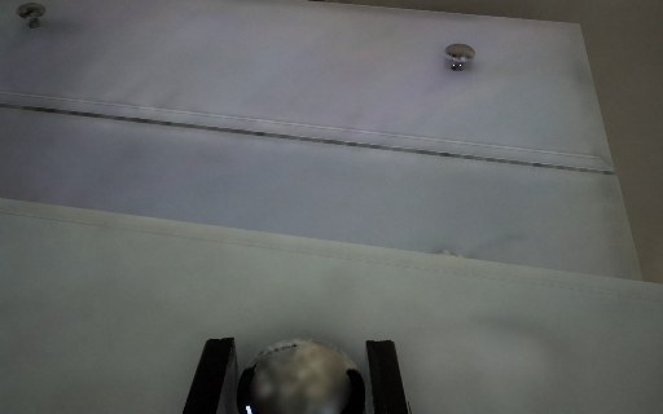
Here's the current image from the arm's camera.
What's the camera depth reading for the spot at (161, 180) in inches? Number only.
20.9
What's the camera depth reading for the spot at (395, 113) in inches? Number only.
23.9
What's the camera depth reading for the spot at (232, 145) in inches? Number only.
22.4
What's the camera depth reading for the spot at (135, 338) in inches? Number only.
7.5
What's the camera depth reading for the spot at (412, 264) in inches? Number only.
8.4
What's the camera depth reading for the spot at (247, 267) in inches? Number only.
8.3
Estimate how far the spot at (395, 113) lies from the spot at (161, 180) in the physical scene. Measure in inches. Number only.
8.8
